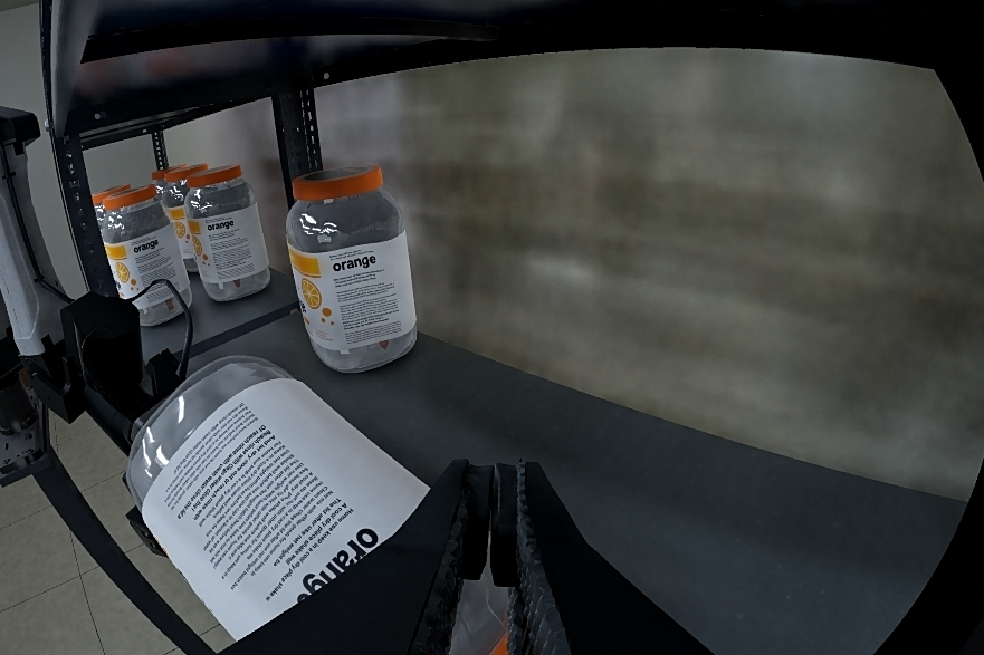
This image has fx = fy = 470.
<question>What's the orange lid jar at (338, 210)'s width?
A) 69 millimeters
B) 280 millimeters
C) 138 millimeters
D) 34 millimeters</question>
<answer>C</answer>
<question>What length does the orange lid jar at (338, 210) have?
A) 243 millimeters
B) 74 millimeters
C) 135 millimeters
D) 41 millimeters</question>
<answer>A</answer>
